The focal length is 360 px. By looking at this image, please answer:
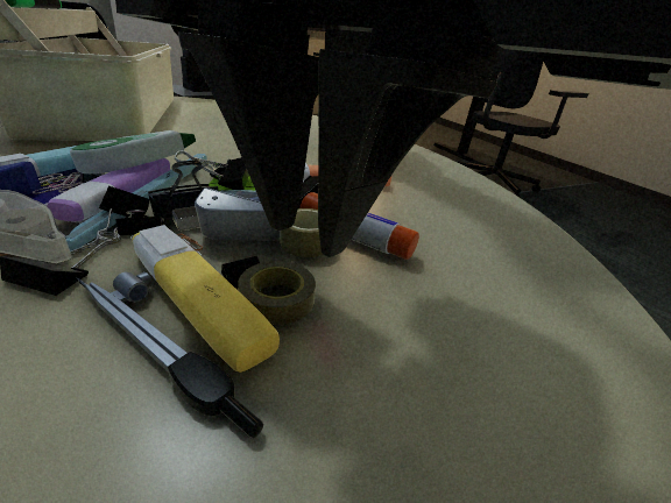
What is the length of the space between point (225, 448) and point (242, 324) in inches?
1.73

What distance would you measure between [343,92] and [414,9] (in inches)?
1.10

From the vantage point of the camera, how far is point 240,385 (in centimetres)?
13.4

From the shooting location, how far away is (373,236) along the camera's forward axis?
0.219 meters

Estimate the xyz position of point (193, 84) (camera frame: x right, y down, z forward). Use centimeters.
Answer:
(-27.9, -32.9, 68.9)

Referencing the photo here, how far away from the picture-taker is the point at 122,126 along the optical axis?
36.5cm

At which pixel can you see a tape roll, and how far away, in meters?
[287, 305], 0.159 meters

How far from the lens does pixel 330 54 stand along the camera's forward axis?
0.086 metres

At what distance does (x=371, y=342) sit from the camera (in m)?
0.161

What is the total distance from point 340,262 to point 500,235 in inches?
5.11

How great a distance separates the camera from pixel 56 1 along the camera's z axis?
15.12 inches

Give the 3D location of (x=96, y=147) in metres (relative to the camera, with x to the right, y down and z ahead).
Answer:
(-0.174, -0.076, 0.252)

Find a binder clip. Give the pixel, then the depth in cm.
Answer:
[125, 203], 22.7 cm

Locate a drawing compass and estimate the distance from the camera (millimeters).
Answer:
(203,392), 122 millimeters

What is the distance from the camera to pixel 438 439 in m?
0.125

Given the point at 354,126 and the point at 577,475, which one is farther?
the point at 577,475

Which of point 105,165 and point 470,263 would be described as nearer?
point 470,263

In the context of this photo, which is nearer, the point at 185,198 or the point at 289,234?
the point at 289,234

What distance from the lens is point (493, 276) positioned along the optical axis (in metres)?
0.217

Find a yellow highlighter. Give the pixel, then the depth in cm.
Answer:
(216,318), 14.2 cm

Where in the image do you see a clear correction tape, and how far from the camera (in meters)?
[14, 231], 0.176 meters

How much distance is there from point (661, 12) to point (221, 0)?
0.116 meters
